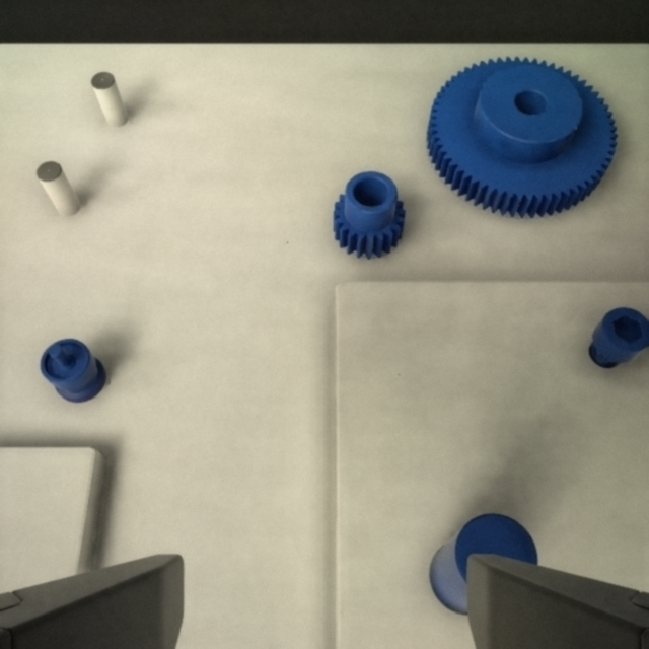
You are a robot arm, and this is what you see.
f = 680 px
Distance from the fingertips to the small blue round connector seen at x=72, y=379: 11 centimetres.
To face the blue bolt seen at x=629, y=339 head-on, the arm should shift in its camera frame up.
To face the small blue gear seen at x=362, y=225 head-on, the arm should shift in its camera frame up.
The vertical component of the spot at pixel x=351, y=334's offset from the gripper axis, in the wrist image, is 4 centimetres up.
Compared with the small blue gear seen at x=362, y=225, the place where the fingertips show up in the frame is lower.
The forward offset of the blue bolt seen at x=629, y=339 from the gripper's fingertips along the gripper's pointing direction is 7 centimetres.
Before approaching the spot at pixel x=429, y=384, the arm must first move 3 centimetres right and 3 centimetres up.
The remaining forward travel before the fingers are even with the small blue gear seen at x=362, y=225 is 10 centimetres.
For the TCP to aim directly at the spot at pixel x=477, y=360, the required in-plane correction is 4 centimetres right and 3 centimetres up.
